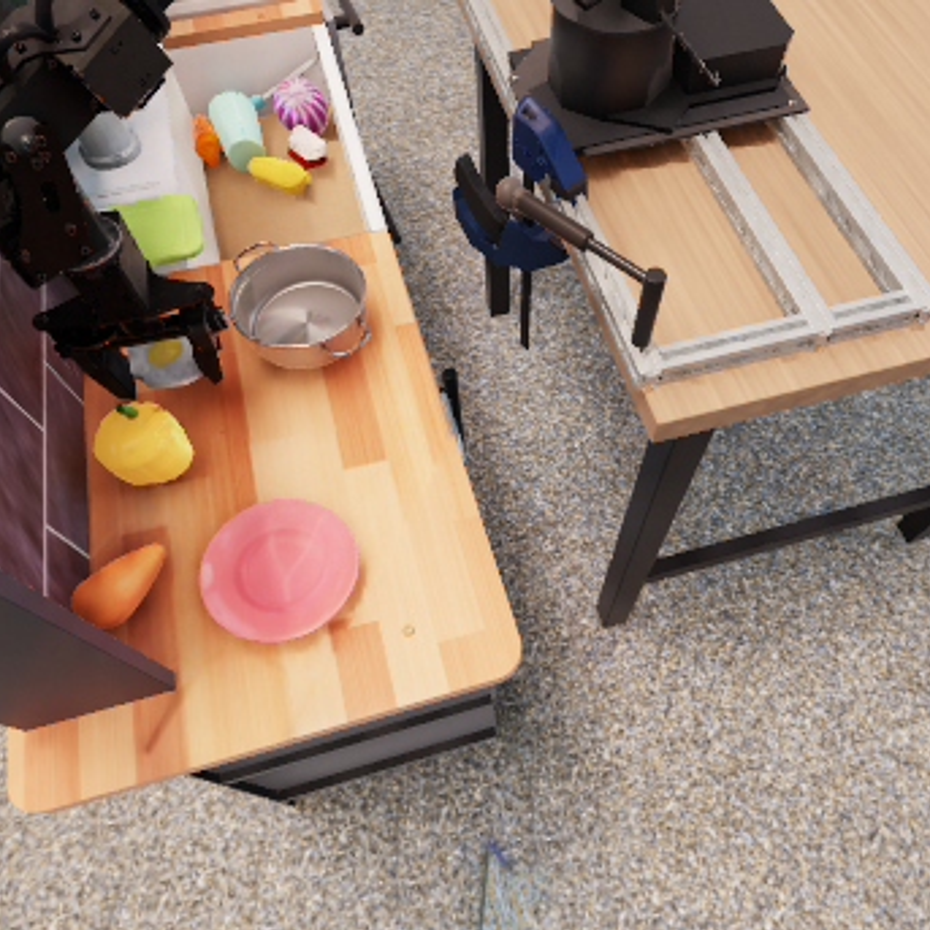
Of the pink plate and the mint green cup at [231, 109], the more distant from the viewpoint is the mint green cup.
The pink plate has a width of 9.5cm.
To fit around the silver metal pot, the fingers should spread 9.9cm.
